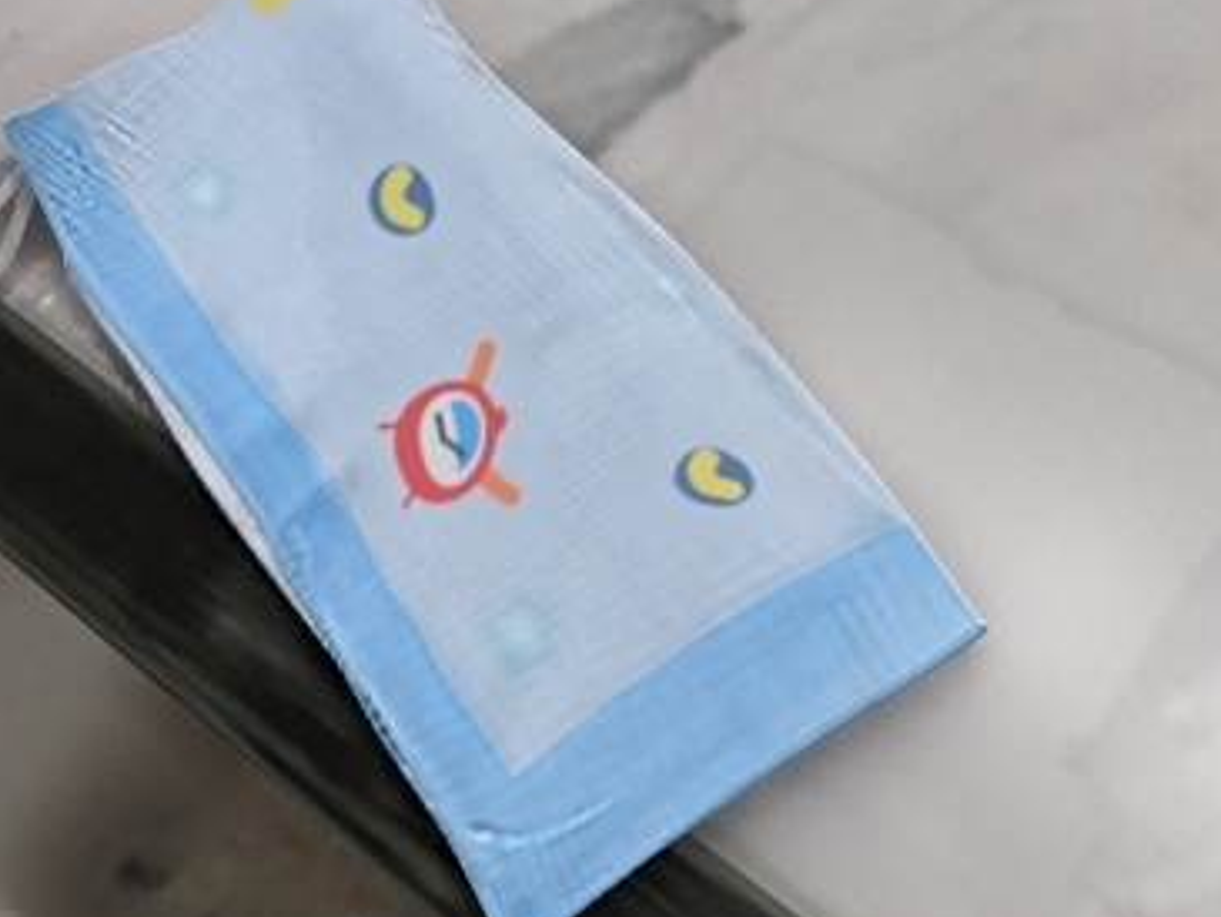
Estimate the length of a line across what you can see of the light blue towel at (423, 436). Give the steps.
Actual size ≈ 13.2 cm
Edge pixels: (268, 571), (661, 231)
Apparent size = √((661 - 268)² + (571 - 231)²) = 520 px
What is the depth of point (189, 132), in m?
0.259
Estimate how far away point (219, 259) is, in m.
0.252
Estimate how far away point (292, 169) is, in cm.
25.6
